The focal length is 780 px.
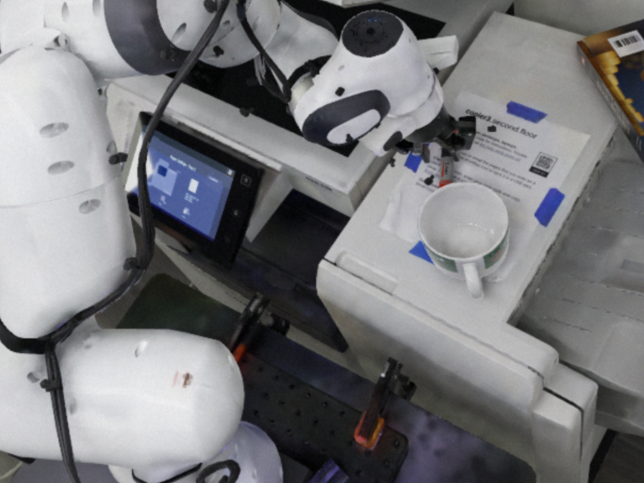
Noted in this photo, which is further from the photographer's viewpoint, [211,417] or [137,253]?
[137,253]

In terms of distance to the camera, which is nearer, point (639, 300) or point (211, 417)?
point (211, 417)

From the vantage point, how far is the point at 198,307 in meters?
1.144

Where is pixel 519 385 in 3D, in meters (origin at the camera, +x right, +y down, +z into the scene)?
(0.253, 0.181, 1.055)

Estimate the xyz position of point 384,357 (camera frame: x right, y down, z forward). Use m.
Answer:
(0.101, 0.187, 1.327)

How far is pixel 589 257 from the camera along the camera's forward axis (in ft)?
3.875

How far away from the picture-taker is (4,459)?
2.295 metres

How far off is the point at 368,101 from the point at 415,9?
0.524 metres

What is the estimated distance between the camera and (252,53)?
76.1 centimetres

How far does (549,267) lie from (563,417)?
0.240 meters

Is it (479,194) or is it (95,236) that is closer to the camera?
(95,236)

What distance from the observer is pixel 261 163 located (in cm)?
131.5

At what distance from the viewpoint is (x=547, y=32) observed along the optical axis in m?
1.287

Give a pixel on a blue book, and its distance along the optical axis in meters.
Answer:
(639, 75), 1.156 meters

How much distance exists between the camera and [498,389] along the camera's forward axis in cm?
108.1

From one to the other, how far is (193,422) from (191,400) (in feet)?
0.055

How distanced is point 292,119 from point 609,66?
0.506 m

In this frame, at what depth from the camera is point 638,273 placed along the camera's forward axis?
1.135 m
